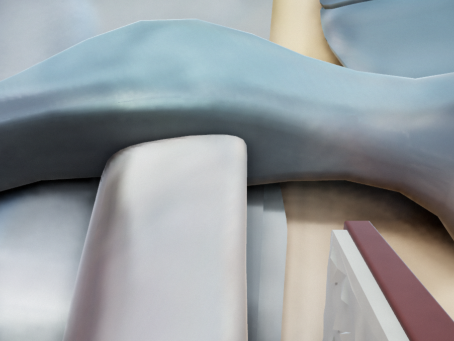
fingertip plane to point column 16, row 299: 14 mm
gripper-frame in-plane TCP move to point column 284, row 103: 19 mm right, then 25 mm up
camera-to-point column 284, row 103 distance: 96 mm
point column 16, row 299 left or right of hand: left
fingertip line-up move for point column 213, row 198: 8 mm right, then 12 mm up
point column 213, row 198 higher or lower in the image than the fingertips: higher
